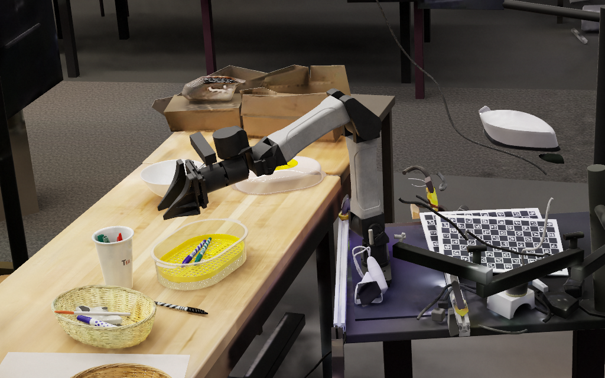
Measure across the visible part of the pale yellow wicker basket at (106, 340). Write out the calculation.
Real size ≈ 21.8 cm
Edges: (51, 309), (153, 321)
Size in pixels = √((153 − 51)² + (321 − 309)²) = 103 px
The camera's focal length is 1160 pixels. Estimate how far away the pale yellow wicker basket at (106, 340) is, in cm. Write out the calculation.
Depth = focal length × real size ÷ size in pixels = 1160 × 21.8 ÷ 103 = 245.5 cm
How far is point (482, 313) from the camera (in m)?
2.61
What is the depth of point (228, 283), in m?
2.58
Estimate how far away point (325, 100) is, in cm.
262.8
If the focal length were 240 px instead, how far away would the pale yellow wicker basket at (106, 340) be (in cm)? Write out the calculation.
Depth = focal length × real size ÷ size in pixels = 240 × 21.8 ÷ 103 = 50.8 cm
